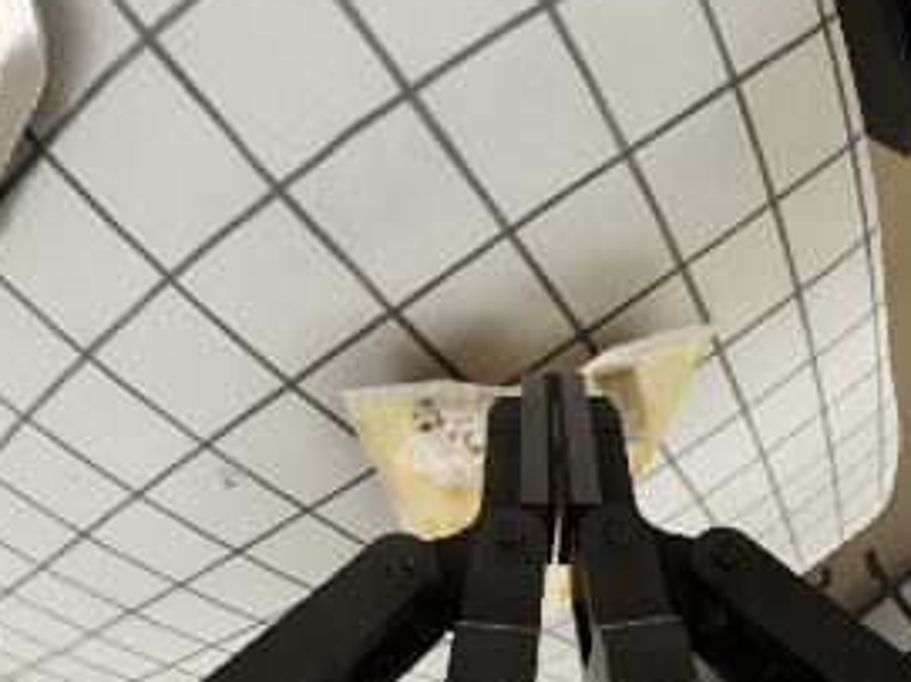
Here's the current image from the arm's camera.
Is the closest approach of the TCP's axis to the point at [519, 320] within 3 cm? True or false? true
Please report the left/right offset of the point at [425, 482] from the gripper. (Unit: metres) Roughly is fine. left by 0.03
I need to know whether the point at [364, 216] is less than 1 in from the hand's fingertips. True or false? false
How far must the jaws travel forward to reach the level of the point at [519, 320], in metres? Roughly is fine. 0.05
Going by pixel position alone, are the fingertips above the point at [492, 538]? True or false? true
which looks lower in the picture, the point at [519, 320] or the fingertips the fingertips
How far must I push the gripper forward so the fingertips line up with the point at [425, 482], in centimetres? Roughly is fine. 1
